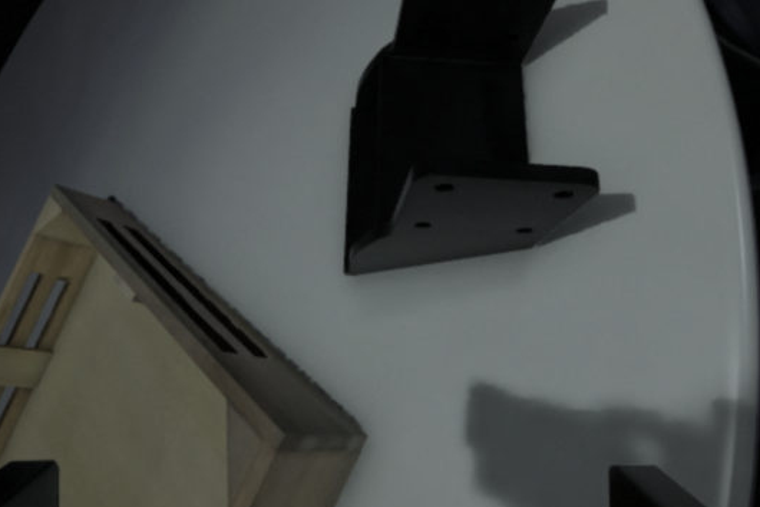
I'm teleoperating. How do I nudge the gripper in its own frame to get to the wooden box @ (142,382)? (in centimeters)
left by 12.7, down by 5.5, forward by 27.8
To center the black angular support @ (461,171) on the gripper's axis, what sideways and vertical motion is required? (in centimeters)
right by 3.5, up by 6.2
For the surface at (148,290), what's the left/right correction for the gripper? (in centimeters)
left by 10.2
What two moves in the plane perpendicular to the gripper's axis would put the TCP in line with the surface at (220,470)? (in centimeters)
left by 6.4, down by 8.2
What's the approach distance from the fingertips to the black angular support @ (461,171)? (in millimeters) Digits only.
65
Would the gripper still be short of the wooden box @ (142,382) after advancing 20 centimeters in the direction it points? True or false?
True
